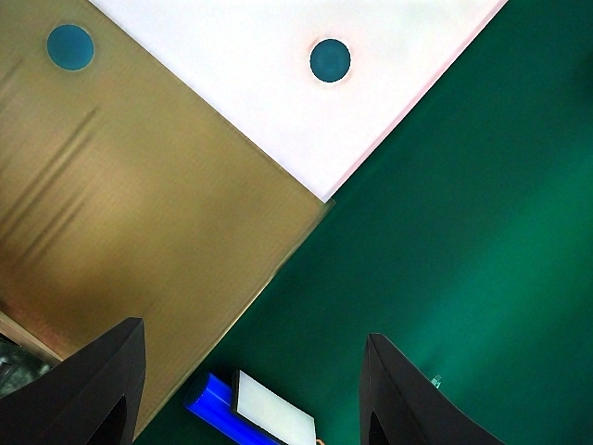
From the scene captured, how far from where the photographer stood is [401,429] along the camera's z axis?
0.283 feet

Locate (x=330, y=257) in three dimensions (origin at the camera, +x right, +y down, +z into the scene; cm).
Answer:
(1.7, 1.7, 30.8)

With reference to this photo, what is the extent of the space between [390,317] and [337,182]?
0.09 meters

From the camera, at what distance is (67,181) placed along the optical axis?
255 mm

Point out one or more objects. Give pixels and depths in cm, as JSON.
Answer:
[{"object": "white backing paper", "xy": [298, 424], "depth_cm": 31.9}]

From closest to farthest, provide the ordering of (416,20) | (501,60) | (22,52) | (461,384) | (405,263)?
(22,52), (416,20), (501,60), (405,263), (461,384)

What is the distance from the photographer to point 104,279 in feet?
0.89

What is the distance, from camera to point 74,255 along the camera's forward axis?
0.870 ft

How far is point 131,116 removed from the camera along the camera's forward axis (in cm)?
25.3

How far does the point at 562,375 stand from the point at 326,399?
147 mm

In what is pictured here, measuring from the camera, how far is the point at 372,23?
26.3cm

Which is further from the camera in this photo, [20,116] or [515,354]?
[515,354]

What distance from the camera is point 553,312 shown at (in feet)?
1.16

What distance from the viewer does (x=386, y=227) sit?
31.1 centimetres

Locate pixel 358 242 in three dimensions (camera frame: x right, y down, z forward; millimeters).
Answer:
(31, 10, 310)

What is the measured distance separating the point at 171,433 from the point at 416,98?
206 millimetres

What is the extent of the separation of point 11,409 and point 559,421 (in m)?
0.38

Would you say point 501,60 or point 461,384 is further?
point 461,384
